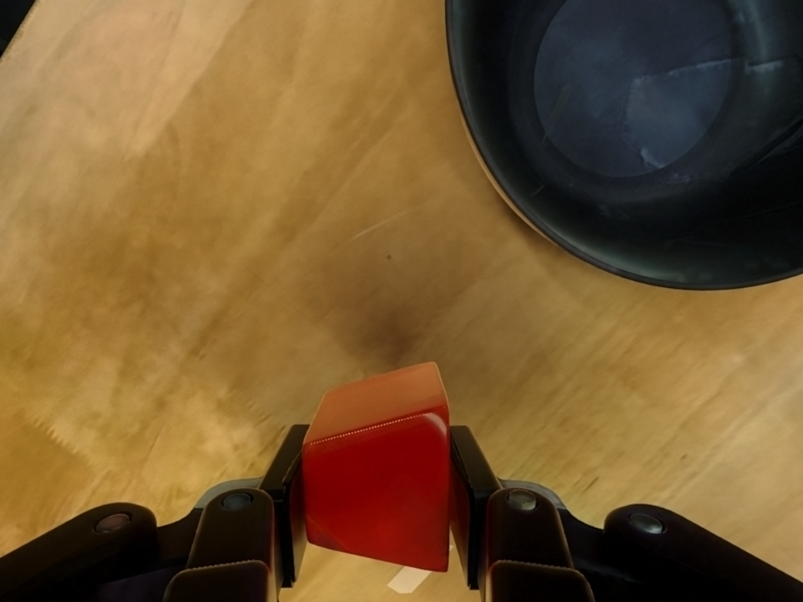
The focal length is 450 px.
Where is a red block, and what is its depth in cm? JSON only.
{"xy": [351, 507], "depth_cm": 9.5}
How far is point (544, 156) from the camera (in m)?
0.195
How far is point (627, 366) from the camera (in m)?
0.218
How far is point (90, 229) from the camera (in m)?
0.209
